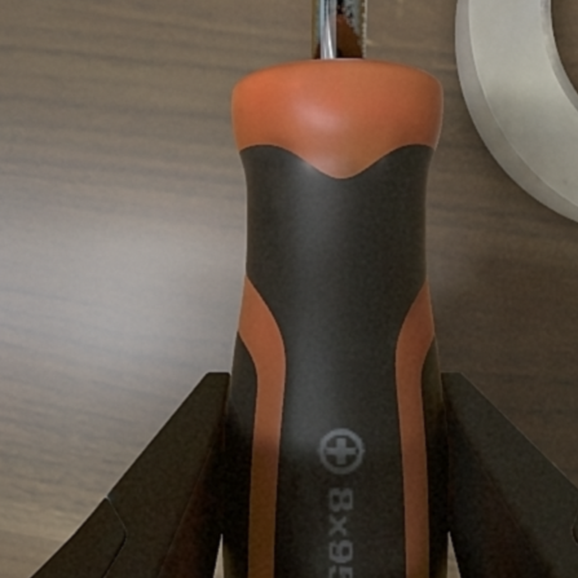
Q: Guess how far the masking tape near (512, 30) is from the lens. Measure in cm. Round it. Format: JSON
A: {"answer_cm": 17}
Q: What's the camera depth reading for the surface at (132, 424), in cm? Round it. Format: JSON
A: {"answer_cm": 21}
Q: Can you see whether the surface at (290, 270) or the surface at (8, 219) is farther from the camera? Format: JSON
A: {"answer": "surface at (8, 219)"}
Q: is the surface at (524, 207) closer than 10 centimeters to the camera
Format: JSON
A: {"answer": false}
Q: Which object lies further away from the lens, the surface at (338, 415) or the surface at (287, 9)? Format: JSON
A: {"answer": "surface at (287, 9)"}
Q: Tell me how far into the scene the surface at (225, 176) sits, measured from the camera. Measure in cm. Round it. Format: JSON
A: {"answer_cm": 20}
Q: I want to know how far the masking tape near (512, 30) is from the surface at (524, 207). Measure in cm. Round it. Format: JSON
A: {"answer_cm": 5}
Q: Between the surface at (132, 424) and the surface at (8, 219), what's the distance, in cm? Round it. Format: JSON
A: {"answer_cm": 7}
